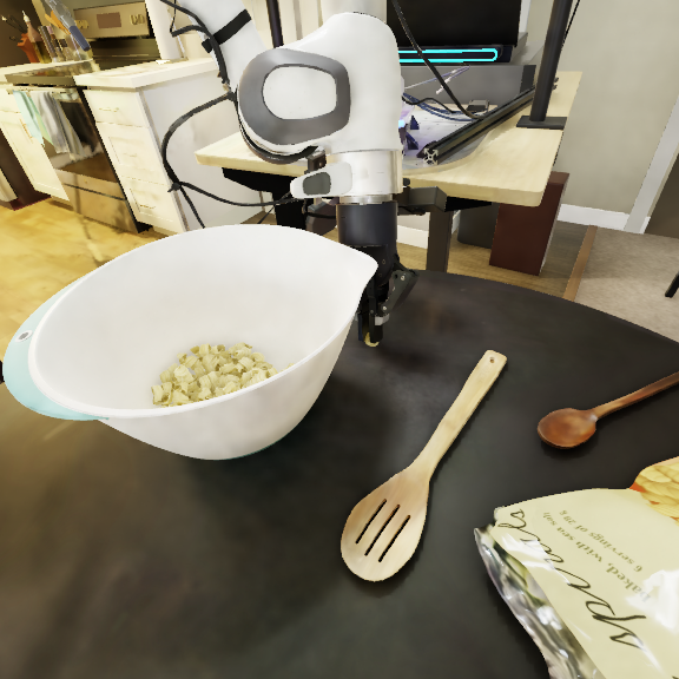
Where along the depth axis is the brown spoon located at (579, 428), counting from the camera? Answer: It's 41.8 centimetres away.
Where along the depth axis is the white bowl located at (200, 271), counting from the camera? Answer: It's 49.1 centimetres away.
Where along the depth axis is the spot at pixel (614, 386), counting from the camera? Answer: It's 46.1 centimetres away.
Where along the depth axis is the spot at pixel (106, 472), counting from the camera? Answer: It's 42.6 centimetres away.
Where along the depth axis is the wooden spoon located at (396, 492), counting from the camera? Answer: It's 38.0 centimetres away.
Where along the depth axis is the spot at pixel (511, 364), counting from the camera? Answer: It's 49.6 centimetres away.
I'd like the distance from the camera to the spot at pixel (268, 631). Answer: I'd estimate 31.7 centimetres.
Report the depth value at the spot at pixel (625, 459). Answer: Roughly 39.6 centimetres from the viewpoint.
